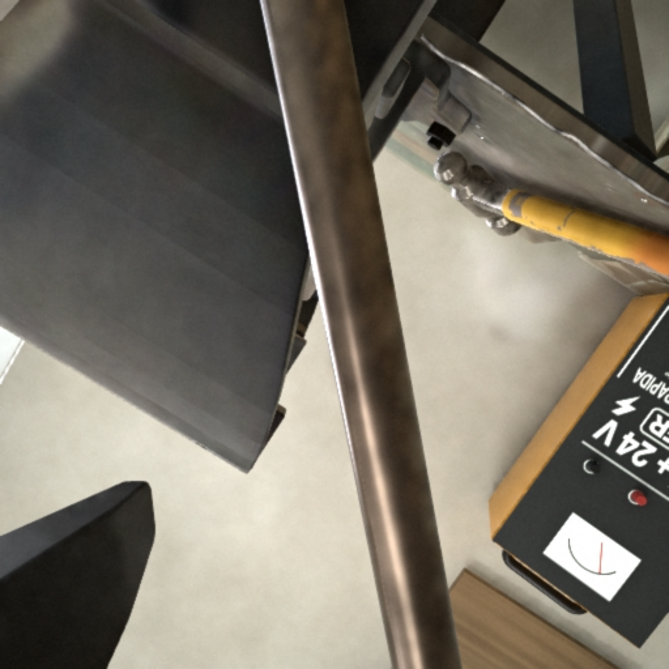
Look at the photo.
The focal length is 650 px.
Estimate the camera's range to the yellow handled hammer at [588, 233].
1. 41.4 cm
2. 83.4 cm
1
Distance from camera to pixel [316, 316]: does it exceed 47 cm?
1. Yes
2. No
1
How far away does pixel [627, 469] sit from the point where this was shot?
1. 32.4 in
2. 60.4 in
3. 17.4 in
1
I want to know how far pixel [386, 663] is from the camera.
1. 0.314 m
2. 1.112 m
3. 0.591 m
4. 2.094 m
2
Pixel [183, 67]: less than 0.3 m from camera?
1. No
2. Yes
2
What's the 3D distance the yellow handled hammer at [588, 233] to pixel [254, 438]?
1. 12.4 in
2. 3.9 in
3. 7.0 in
1
